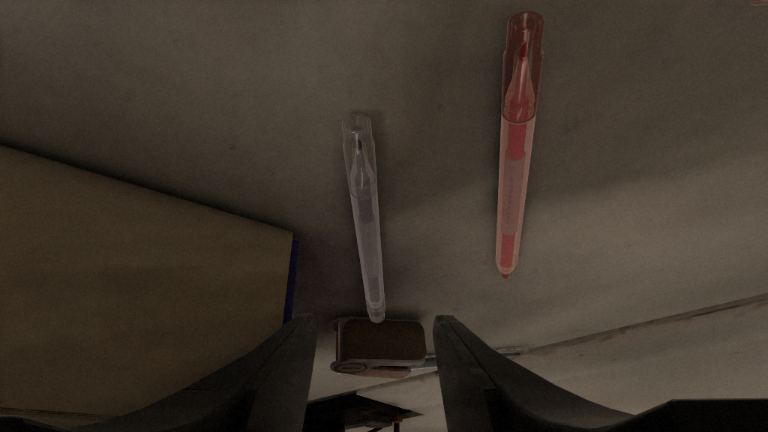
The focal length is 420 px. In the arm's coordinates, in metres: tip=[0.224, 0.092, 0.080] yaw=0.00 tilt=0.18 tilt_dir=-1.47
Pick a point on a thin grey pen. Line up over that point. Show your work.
Thin grey pen: at (370, 217)
Going straight down, the gripper lands at: (372, 208)
Error right in the image ~ -0.001 m
Error up in the image ~ -0.005 m
Image right, in the arm's axes = (cos(yaw), sin(yaw)) = (cos(0.00), sin(0.00)) = (1.000, 0.000)
Image up, in the arm's axes = (-sin(yaw), cos(yaw)) = (0.000, 1.000)
Move = error right * image right + error up * image up = -0.001 * (1.000, 0.000) + (-0.005) * (0.000, 1.000) = (-0.001, -0.005) m
Target = tip + move = (0.224, 0.092) + (-0.001, -0.005) = (0.223, 0.087) m
Distance to move = sqrt((-0.001)**2 + (-0.005)**2) = 0.005 m
Lined up to begin with (within 0.02 m)? 0.005 < 0.02, so yes
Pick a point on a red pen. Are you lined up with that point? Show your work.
Red pen: at (505, 262)
Going straight down, the gripper lands at: (372, 208)
Error right in the image ~ 0.064 m
Error up in the image ~ -0.046 m
Image right, in the arm's axes = (cos(yaw), sin(yaw)) = (cos(0.00), sin(0.00)) = (1.000, 0.000)
Image up, in the arm's axes = (-sin(yaw), cos(yaw)) = (0.000, 1.000)
Move = error right * image right + error up * image up = 0.064 * (1.000, 0.000) + (-0.046) * (0.000, 1.000) = (0.064, -0.046) m
Target = tip + move = (0.224, 0.092) + (0.064, -0.046) = (0.288, 0.046) m
Distance to move = sqrt(0.064**2 + (-0.046)**2) = 0.079 m
Lined up (within 0.02 m)? 0.079 >= 0.02, so no
